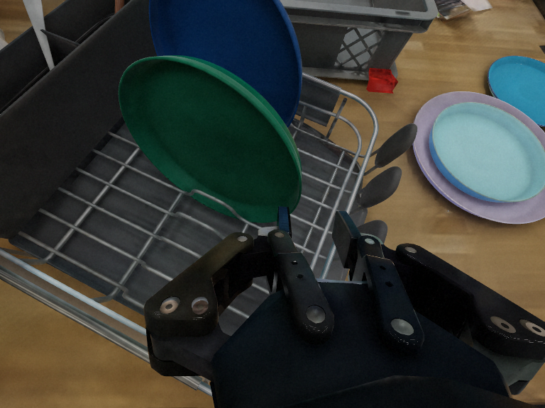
how far till the fingertips are even with the light turquoise plate located at (468, 143)
[A] 27 centimetres [B] 13 centimetres [C] 9 centimetres [D] 19 centimetres
Answer: [A]
how far is the green plate located at (218, 129) in front of gripper along the direction its pointing
[A] 2 centimetres [B] 7 centimetres [C] 3 centimetres [D] 5 centimetres
Answer: [B]
How much further along its pointing direction must the tool tip go to reach the level of the point at (242, 173)?
[A] 9 centimetres [B] 6 centimetres
Answer: [A]
How far should the end effector advance along its axis to be level with the point at (230, 40)?
[A] 20 centimetres [B] 14 centimetres [C] 29 centimetres [D] 42 centimetres
Answer: [B]
